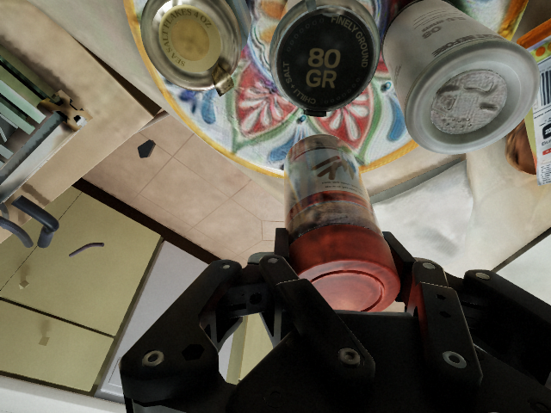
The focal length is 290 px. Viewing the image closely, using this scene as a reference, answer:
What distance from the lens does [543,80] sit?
19.1 centimetres

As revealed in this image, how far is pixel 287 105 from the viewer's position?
25.0 cm

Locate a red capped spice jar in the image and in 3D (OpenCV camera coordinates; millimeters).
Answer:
(328, 171), at (31, -20, 168)

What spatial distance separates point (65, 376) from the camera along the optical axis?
109.4 cm

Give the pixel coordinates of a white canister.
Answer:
(413, 34)

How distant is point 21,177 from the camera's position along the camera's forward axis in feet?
1.186

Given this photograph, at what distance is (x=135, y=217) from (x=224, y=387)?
1787mm

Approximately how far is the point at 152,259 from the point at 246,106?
5.086 feet

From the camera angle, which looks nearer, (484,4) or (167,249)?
(484,4)

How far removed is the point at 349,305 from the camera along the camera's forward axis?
14.2cm

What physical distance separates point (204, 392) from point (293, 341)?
0.026m

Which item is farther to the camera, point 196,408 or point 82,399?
point 82,399

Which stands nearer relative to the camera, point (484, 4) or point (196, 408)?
point (196, 408)

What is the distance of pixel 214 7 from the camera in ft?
0.443

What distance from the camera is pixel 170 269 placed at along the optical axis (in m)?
1.620

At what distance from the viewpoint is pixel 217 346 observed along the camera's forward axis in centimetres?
10.5

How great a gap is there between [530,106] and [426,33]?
0.058 meters

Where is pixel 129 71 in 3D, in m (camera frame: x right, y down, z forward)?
(-0.124, -0.114, 0.245)

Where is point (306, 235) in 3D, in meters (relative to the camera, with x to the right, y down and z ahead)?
(0.014, 0.014, 0.136)
